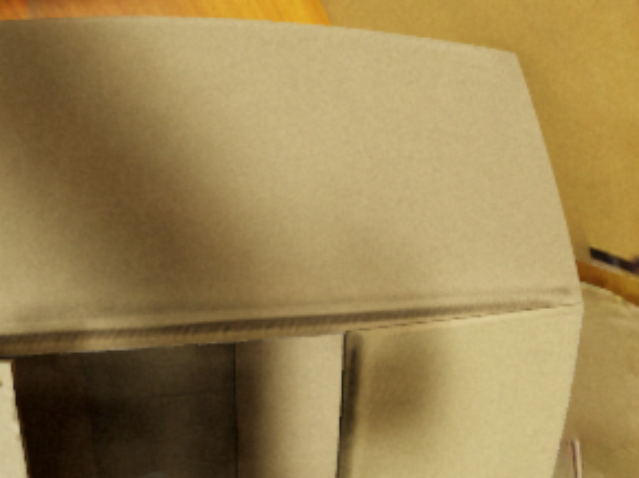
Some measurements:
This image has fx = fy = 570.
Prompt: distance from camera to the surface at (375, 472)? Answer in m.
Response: 0.247 metres.

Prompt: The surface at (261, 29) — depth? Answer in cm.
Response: 26.5 centimetres.

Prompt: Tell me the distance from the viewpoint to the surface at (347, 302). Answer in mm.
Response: 235 millimetres.

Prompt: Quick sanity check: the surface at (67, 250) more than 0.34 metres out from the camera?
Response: No.

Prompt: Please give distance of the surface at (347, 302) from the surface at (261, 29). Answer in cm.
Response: 13.5 centimetres.

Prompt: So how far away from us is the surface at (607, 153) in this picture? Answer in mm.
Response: 317 millimetres.

